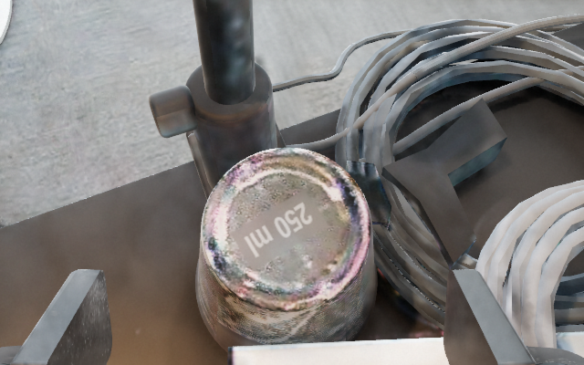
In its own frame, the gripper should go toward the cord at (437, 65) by 7.5 centimeters right and 2.8 centimeters up.
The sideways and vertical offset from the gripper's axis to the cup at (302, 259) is 0.6 centimeters right and 1.3 centimeters down.
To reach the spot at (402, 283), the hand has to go right.
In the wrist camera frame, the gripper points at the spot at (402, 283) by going down.
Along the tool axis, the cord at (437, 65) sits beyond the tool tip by 16.8 centimeters.
